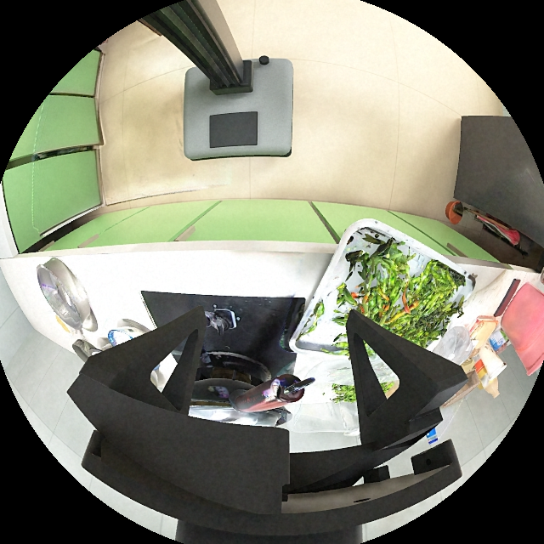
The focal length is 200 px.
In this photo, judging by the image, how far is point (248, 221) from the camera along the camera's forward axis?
609 mm

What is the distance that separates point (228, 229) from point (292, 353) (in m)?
0.368

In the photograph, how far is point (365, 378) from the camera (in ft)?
0.285

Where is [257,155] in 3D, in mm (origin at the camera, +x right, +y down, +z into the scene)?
(-63, -524, 781)

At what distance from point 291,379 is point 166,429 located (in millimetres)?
142

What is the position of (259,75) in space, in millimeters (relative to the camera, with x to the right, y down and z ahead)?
(-49, -786, 504)

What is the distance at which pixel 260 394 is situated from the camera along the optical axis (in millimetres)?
164

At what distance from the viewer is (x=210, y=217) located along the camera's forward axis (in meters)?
0.661

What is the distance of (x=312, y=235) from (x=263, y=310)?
26.4cm

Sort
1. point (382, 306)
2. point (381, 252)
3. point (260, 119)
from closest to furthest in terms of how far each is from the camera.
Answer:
point (381, 252) < point (382, 306) < point (260, 119)

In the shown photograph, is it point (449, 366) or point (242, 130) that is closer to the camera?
point (449, 366)

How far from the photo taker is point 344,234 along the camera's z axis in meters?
0.238

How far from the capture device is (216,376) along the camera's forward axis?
0.444 m

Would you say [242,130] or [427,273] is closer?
[427,273]

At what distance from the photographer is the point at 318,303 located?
0.309 meters

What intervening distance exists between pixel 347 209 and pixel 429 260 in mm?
611

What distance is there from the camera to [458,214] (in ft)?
2.943

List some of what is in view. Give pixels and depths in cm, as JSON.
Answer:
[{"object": "round metal kitchenware", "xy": [68, 286], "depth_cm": 29.1}]
